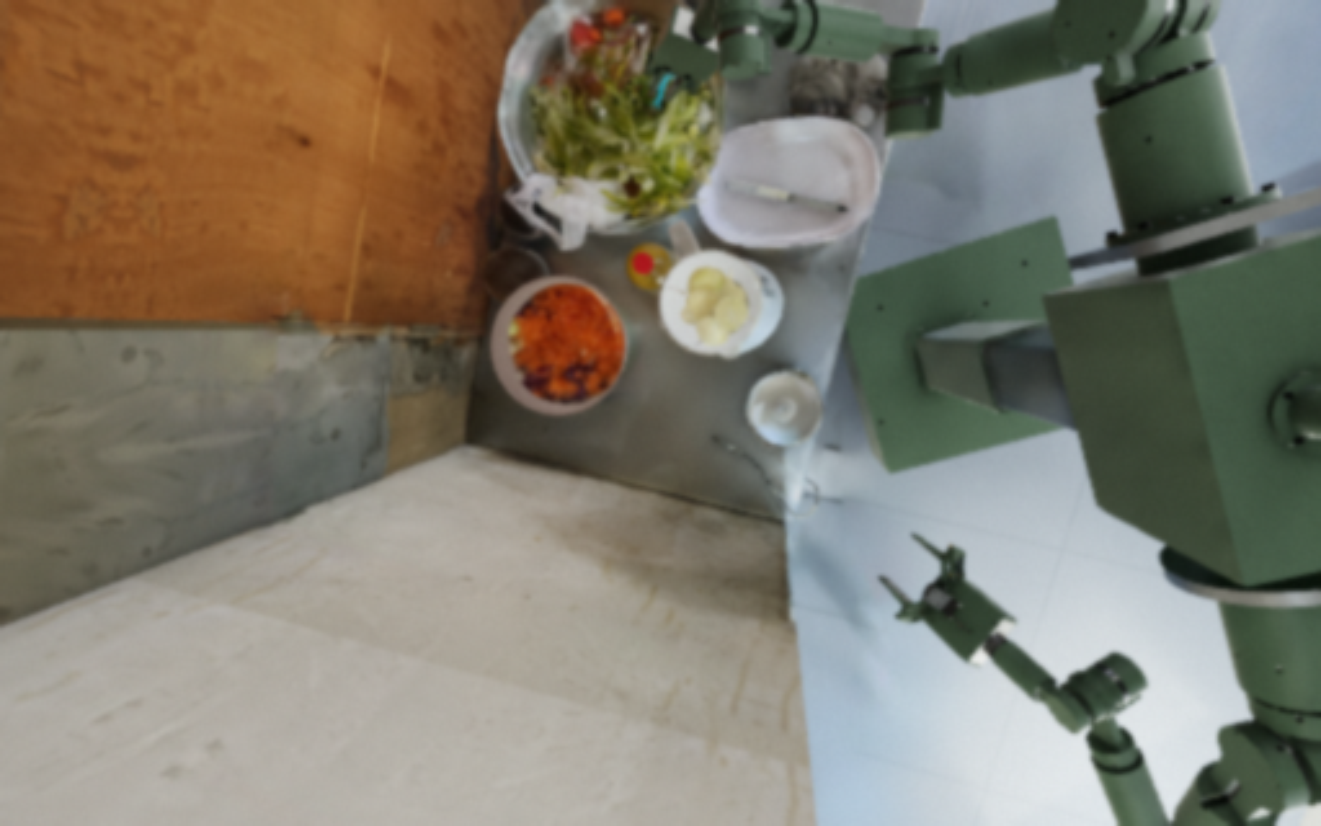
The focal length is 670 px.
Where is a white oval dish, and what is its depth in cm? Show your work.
Position in the image: (798, 151)
Edges: (788, 118), (788, 245)
Apparent size = 245 - 118 = 127 px
Real size ≈ 22.3 cm
Distance from the camera = focal length · real size / apparent size = 670 · 22.3 / 127 = 117.6 cm
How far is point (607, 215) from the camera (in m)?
1.235
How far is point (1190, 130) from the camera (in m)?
0.634
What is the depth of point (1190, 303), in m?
0.604
